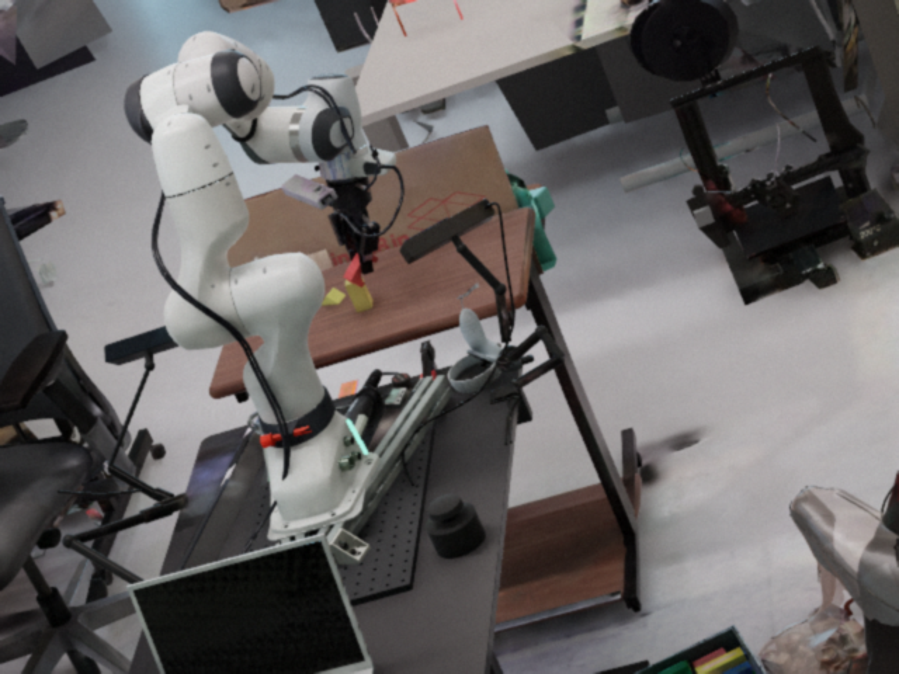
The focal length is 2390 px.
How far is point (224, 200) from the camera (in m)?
3.594
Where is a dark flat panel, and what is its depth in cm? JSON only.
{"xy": [207, 534], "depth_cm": 388.0}
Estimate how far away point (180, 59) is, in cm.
374.0
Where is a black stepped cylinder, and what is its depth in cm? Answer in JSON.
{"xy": [460, 518], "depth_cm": 356.2}
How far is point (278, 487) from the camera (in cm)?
370.4
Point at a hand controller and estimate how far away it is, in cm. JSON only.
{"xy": [489, 355], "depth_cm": 398.5}
